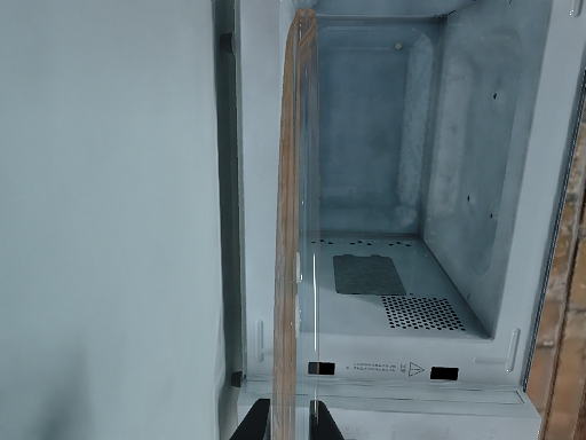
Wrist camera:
1. Along the viewing direction, how far away is the turntable plate at (302,379)?
87 millimetres
2. Find the distance between the spot at (86,229) and the camera.
145 millimetres
3. Judging by depth only, is the spot at (475,173) nearer to the viewer than the spot at (524,372)?
nope
4. Report the point-to-point distance between the spot at (86,229) and the turntable plate at (302,379).
95 millimetres
5. Out of the spot at (538,321) and the spot at (65,368), which one is the farther away?
the spot at (538,321)
6. Given 150 millimetres, is the spot at (270,172) nearer the camera than that?
nope
